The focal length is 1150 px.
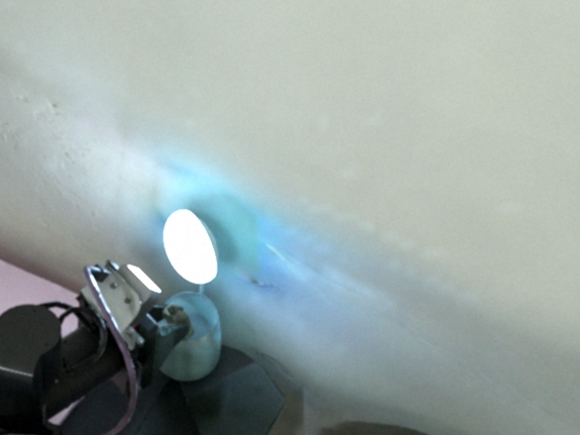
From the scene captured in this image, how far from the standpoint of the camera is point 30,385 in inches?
38.58

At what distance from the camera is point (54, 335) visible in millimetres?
998

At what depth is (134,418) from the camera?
126.8 cm

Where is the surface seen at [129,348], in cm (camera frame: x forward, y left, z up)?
(107.6, 14.8, -12.1)

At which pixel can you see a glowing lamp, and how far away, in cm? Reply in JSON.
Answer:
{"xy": [183, 360], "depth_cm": 125.3}

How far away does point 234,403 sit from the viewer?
128.8 centimetres

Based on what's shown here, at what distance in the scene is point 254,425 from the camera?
127.6 cm

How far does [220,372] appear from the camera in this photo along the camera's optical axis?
130.7 cm

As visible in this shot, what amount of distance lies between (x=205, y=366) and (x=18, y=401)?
30.9 centimetres

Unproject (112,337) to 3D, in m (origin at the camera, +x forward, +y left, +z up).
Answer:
(1.085, 0.165, -0.112)

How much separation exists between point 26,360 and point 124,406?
0.312 meters

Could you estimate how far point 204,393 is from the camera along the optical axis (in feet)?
4.237

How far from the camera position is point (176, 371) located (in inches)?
50.22
